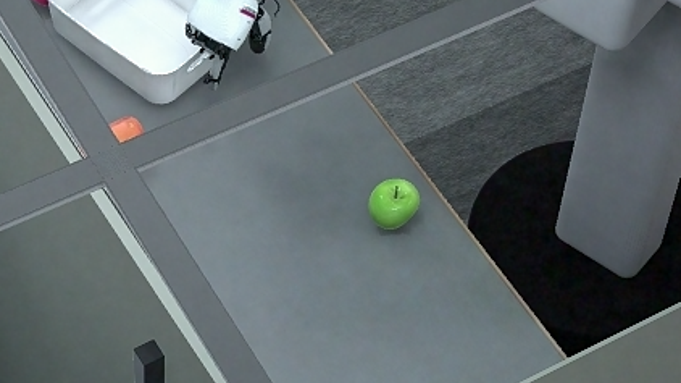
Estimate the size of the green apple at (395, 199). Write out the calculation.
Physical span ≈ 8.1 cm
Opposite edges: (374, 221), (411, 184)
Apparent span = √((411 - 374)² + (221 - 184)²) = 52 px
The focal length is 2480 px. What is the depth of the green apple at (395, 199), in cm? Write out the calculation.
Distance from the camera = focal length · physical span / apparent span = 2480 · 8.1 / 52 = 386.3 cm
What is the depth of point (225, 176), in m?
3.90
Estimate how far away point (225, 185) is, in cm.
389.4
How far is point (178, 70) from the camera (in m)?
3.92
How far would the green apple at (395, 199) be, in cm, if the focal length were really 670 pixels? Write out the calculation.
Distance from the camera = focal length · physical span / apparent span = 670 · 8.1 / 52 = 104.4 cm
